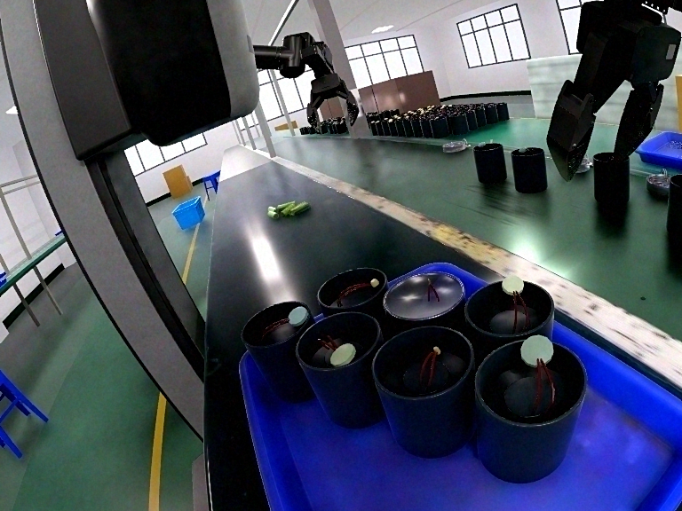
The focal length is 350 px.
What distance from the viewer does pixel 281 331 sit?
29.8cm

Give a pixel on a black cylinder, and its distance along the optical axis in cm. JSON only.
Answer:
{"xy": [607, 169], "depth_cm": 40.2}

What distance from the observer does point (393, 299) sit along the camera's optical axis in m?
0.267

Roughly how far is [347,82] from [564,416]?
1.806 metres

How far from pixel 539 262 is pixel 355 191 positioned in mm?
537

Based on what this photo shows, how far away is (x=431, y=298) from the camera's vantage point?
253 mm

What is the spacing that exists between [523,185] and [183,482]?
1402mm

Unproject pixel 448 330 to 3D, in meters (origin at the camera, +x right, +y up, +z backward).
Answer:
(0.069, -0.048, -0.215)

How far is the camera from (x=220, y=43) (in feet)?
1.054

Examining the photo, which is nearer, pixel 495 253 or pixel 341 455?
pixel 341 455

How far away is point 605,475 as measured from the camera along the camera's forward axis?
0.460 ft

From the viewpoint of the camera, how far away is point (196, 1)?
0.284 m

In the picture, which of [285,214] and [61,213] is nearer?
[61,213]

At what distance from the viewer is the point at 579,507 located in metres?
0.131

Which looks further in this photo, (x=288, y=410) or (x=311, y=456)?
(x=288, y=410)

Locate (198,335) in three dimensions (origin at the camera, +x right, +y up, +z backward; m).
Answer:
(-0.233, -0.132, -0.533)

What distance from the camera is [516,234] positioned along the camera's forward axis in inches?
17.45

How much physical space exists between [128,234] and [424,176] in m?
0.652
